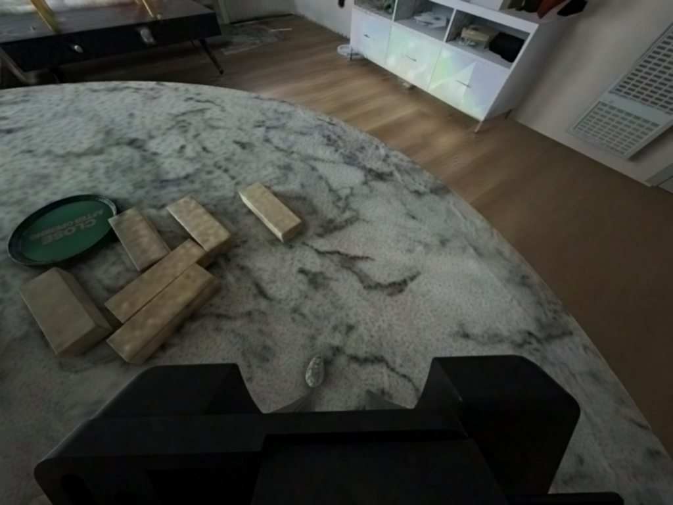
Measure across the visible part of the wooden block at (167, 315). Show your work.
Actual span ≈ 2.8 cm
Edges: (152, 300), (178, 327)
Span in pixels = √((178 - 152)² + (327 - 300)²) = 37 px
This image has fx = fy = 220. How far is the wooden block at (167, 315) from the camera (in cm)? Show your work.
Distance = focal length · actual span / span in pixels = 220 · 2.8 / 37 = 16.6 cm
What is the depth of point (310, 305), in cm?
18.9
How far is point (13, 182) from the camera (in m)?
0.247
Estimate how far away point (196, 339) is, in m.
0.171
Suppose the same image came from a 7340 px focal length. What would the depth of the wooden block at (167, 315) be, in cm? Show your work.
Distance = focal length · actual span / span in pixels = 7340 · 2.8 / 37 = 555.5 cm
